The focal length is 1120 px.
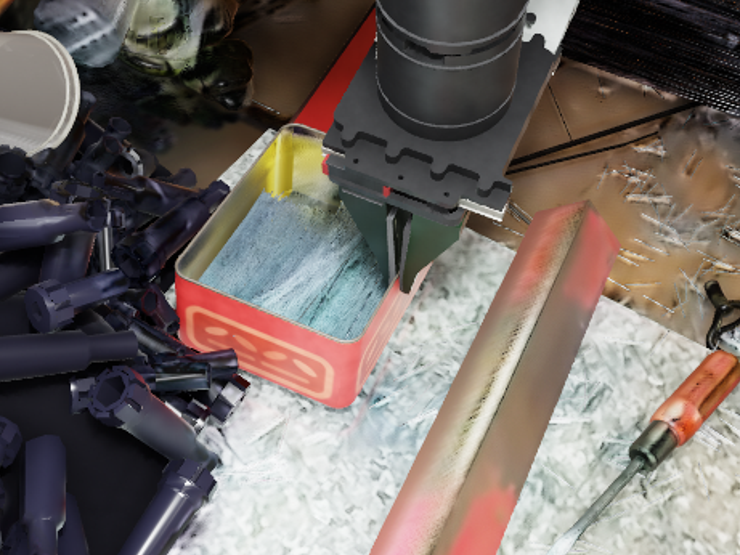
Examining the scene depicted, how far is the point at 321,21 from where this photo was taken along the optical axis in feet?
2.535

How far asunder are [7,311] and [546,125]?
398 millimetres

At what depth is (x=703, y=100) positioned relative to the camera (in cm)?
73.5

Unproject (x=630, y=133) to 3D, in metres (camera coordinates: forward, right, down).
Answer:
(0.733, 0.169, -0.093)

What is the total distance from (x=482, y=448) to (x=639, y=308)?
0.575 feet

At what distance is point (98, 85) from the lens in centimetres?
70.7

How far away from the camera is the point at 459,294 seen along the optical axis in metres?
0.598

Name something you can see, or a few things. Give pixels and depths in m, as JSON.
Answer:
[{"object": "red handled screwdriver", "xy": [662, 432], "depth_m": 0.533}, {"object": "angled metal strip", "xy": [490, 405], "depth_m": 0.526}, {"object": "small black hardware", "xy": [718, 297], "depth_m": 0.638}]

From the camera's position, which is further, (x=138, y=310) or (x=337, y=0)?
(x=337, y=0)

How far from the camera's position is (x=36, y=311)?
44.0cm

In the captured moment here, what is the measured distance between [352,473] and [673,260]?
257mm

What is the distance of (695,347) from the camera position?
593 mm

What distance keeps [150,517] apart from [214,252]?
0.143 metres

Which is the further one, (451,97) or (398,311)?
(398,311)

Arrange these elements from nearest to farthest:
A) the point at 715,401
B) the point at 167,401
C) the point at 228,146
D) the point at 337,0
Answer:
the point at 167,401
the point at 715,401
the point at 228,146
the point at 337,0

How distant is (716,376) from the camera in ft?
1.821

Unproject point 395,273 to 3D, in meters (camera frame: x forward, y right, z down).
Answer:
(0.520, 0.012, -0.002)

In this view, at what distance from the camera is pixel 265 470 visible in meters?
0.517
